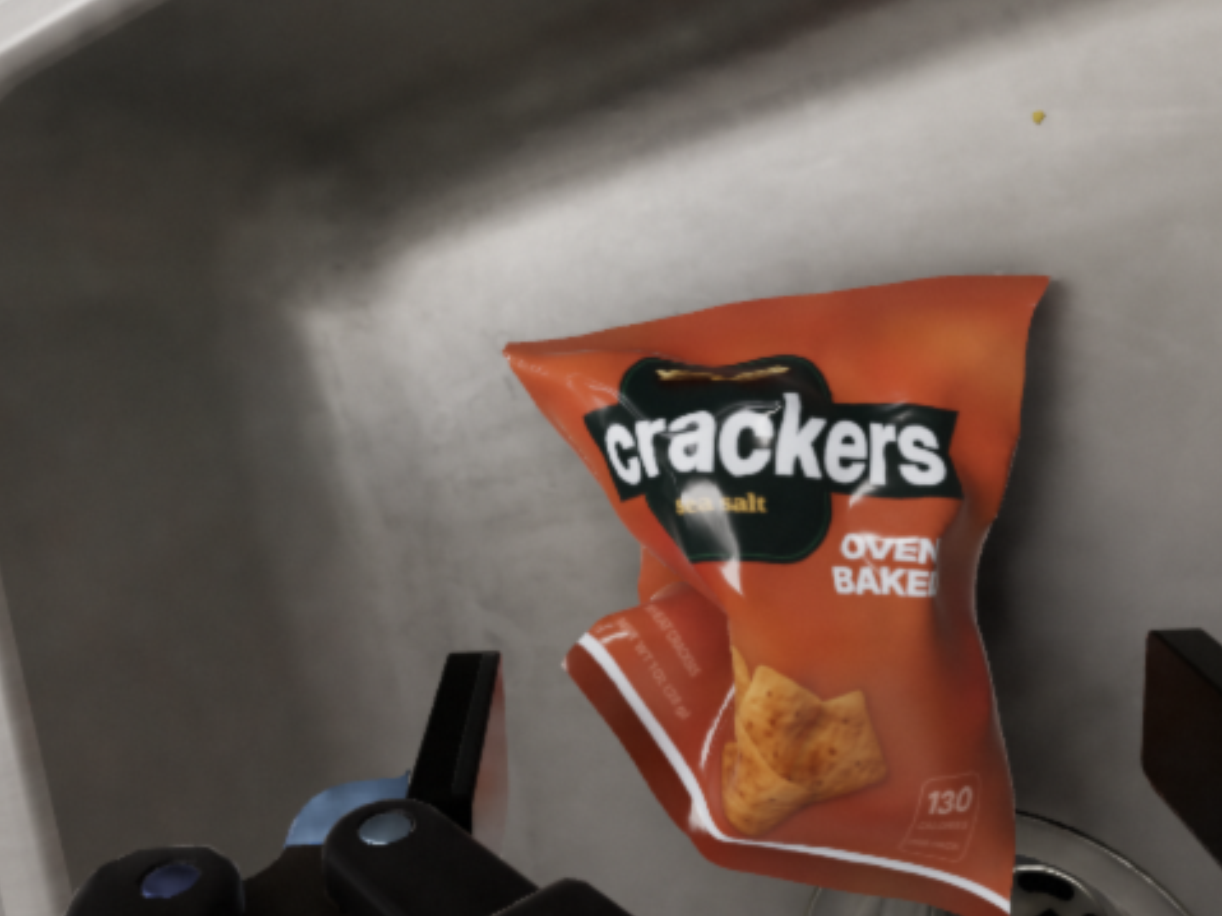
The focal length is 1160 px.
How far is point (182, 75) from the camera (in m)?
0.281
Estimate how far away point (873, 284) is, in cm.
29.5
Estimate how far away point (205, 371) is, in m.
0.345
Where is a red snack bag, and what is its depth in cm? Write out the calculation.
Location: (853, 519)
Opposite edges: (746, 872), (777, 296)
Size in the image = sqrt((777 - 746)^2 + (872 - 296)^2) = 577 px
True size: about 13.5 cm
Depth = focal length * true size / size in the image = 1160 * 13.5 / 577 = 27.1 cm
